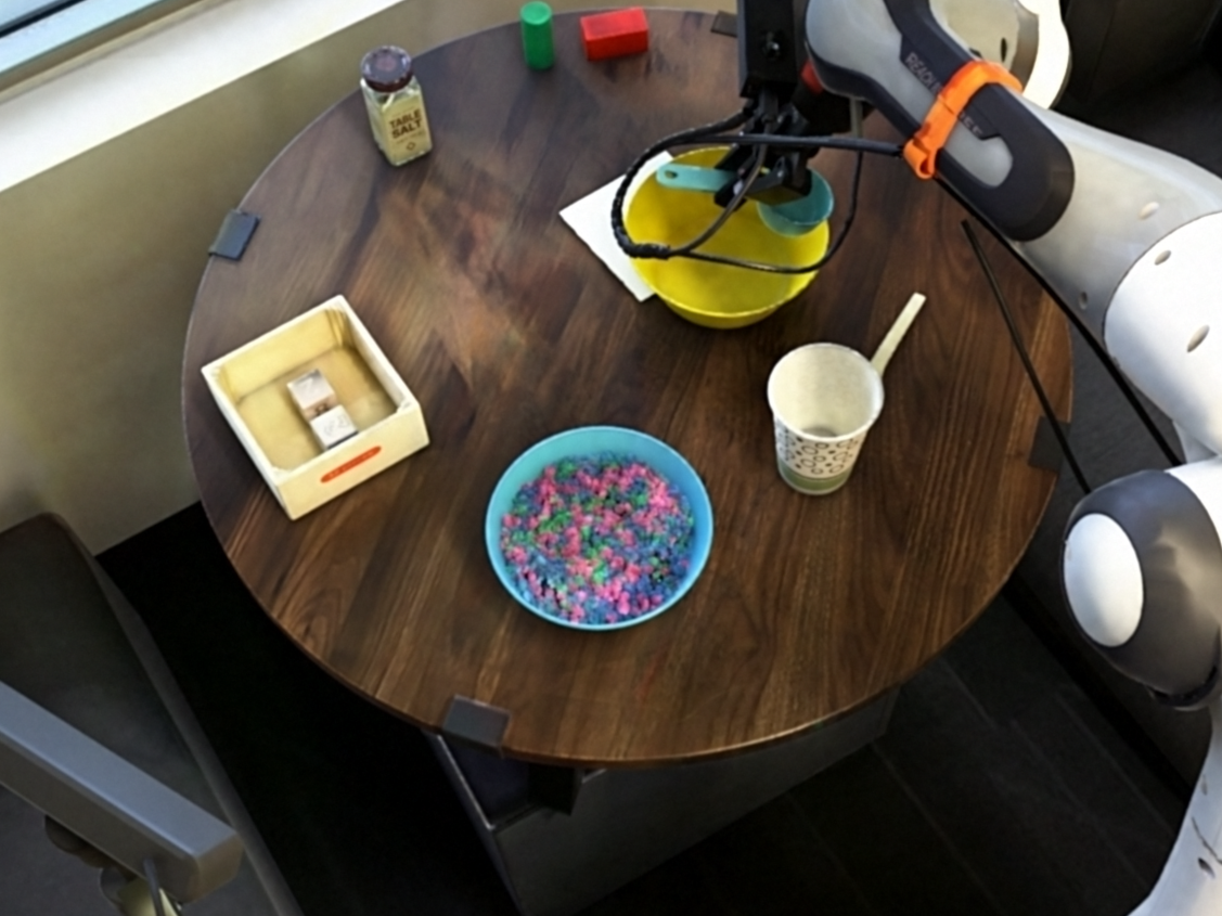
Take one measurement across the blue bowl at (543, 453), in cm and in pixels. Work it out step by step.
Physical size ≈ 17.5 cm
Edges: (486, 528), (712, 528)
Size in the image = 712 - 486 = 226 px
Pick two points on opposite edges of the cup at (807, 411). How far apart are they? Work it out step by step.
Physical size ≈ 8.4 cm
Edges: (768, 392), (863, 439)
Size in the image = √((863 - 768)² + (439 - 392)²) = 106 px
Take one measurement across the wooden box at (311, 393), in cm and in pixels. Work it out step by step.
Physical size ≈ 14.5 cm
Edges: (275, 329), (361, 481)
Size in the image = √((361 - 275)² + (481 - 329)²) = 175 px
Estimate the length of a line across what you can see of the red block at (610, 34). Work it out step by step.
Physical size ≈ 6.5 cm
Edges: (582, 40), (648, 28)
Size in the image = √((648 - 582)² + (40 - 28)²) = 67 px
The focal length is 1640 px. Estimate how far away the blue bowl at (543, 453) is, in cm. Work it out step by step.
Distance from the camera = focal length × physical size / size in the image = 1640 × 17.5 / 226 = 127.0 cm
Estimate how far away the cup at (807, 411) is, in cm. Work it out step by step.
Distance from the camera = focal length × physical size / size in the image = 1640 × 8.4 / 106 = 130.0 cm
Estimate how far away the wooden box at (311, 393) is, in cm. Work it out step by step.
Distance from the camera = focal length × physical size / size in the image = 1640 × 14.5 / 175 = 135.9 cm
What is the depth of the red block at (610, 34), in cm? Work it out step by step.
Distance from the camera = focal length × physical size / size in the image = 1640 × 6.5 / 67 = 159.1 cm
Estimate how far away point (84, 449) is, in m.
2.21
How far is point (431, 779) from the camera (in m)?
2.33
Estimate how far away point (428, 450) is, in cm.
137.1
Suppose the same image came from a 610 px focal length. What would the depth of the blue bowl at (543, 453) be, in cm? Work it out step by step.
Distance from the camera = focal length × physical size / size in the image = 610 × 17.5 / 226 = 47.2 cm
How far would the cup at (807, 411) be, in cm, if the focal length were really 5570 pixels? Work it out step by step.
Distance from the camera = focal length × physical size / size in the image = 5570 × 8.4 / 106 = 441.4 cm
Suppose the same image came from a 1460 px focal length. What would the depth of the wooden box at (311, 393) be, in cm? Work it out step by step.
Distance from the camera = focal length × physical size / size in the image = 1460 × 14.5 / 175 = 121.0 cm
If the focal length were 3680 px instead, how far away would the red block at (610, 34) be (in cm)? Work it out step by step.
Distance from the camera = focal length × physical size / size in the image = 3680 × 6.5 / 67 = 357.0 cm
